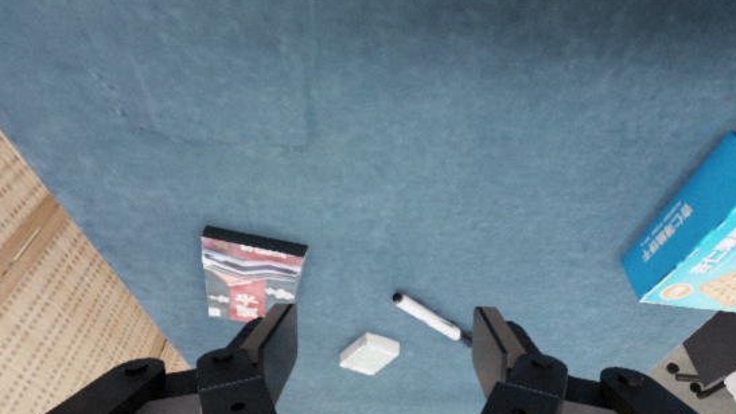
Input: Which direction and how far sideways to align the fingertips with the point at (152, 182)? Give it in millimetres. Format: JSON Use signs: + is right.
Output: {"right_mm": -203}
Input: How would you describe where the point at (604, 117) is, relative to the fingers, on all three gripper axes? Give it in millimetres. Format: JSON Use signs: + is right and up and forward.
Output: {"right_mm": 158, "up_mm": 86, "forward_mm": 180}
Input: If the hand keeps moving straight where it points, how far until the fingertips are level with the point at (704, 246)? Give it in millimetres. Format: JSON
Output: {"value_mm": 190}
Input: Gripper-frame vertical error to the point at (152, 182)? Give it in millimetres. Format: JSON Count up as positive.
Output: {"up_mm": 35}
